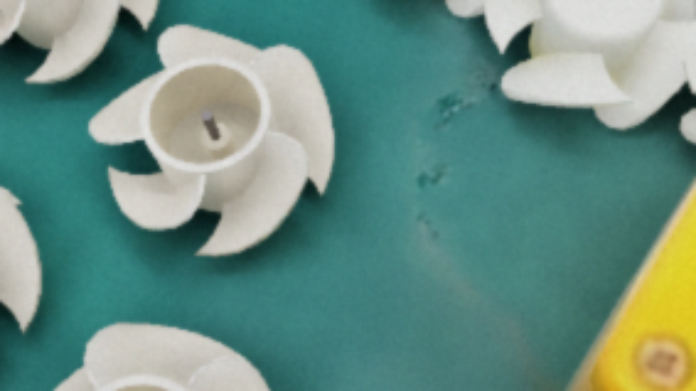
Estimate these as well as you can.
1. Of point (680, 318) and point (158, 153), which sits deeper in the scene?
Point (158, 153).
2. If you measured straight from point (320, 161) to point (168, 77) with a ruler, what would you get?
3.3 cm.
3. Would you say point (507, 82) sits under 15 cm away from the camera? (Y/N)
N.
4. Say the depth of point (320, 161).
17.3 cm.
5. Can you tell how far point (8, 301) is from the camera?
16.6 cm.
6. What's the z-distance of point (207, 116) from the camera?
16.4 cm.
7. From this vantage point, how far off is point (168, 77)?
16.7 cm.
